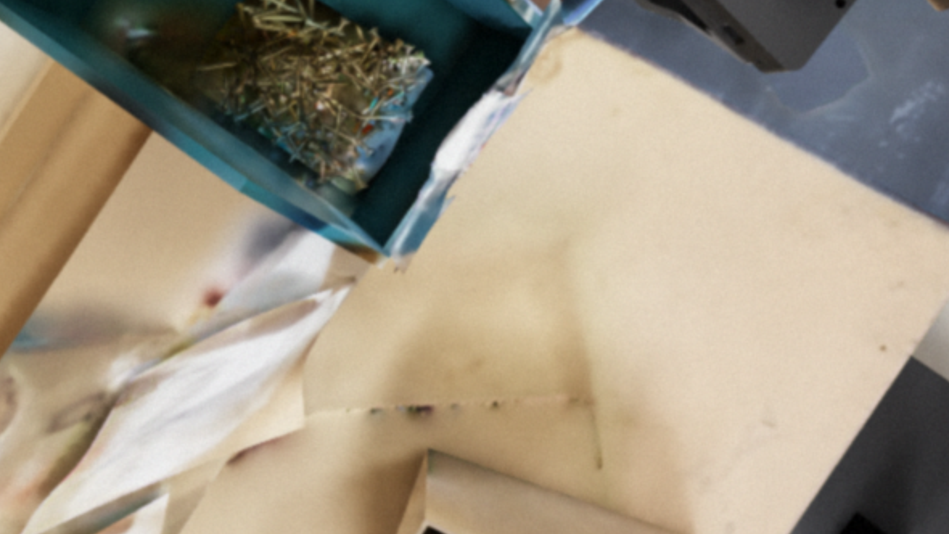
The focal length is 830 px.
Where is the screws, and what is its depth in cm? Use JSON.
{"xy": [282, 37], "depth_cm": 41.5}
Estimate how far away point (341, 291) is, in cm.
46.1
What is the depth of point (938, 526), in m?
1.191
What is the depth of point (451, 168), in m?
0.363
